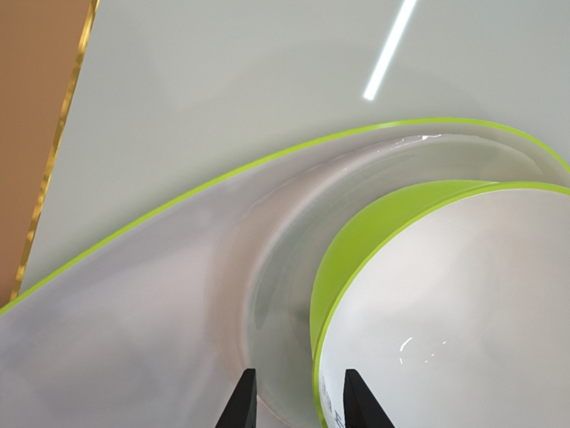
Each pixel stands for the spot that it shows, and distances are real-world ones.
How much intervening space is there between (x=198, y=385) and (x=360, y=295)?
0.289 ft

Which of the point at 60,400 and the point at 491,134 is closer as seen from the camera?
the point at 491,134

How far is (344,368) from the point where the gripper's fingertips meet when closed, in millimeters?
50

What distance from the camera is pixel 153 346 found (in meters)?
0.179

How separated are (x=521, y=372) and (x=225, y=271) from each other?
131mm

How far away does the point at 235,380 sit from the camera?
189 millimetres

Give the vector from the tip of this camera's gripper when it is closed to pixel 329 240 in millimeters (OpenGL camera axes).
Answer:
(15, 41, -53)

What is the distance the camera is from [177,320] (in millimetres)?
178

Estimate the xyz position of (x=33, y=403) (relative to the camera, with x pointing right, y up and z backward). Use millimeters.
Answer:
(-113, -85, -179)

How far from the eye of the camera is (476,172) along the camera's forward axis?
0.172 m

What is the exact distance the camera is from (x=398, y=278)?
18.0cm

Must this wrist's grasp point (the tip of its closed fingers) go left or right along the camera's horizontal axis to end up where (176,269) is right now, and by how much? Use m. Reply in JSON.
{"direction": "left", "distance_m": 0.051}

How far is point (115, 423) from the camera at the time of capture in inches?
7.40

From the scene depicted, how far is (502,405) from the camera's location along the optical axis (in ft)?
0.530

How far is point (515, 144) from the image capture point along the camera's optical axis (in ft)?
0.495

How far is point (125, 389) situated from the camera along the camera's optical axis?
7.22 inches

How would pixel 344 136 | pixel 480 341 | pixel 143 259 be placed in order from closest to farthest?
pixel 344 136, pixel 143 259, pixel 480 341

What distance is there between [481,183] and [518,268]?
0.242ft

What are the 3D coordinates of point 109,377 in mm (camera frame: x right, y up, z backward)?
(-80, -74, -181)

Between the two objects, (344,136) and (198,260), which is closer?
(344,136)

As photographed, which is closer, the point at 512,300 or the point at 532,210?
the point at 532,210

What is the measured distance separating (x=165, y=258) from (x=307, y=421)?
3.80 inches

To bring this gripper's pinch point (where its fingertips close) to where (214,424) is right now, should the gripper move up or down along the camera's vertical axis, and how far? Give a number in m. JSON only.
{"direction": "down", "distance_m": 0.052}

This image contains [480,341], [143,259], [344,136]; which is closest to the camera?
[344,136]

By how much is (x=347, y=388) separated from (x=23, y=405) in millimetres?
153

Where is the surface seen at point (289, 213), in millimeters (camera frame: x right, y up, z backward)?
(2, 0, -148)

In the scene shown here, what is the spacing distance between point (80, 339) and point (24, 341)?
2.1cm
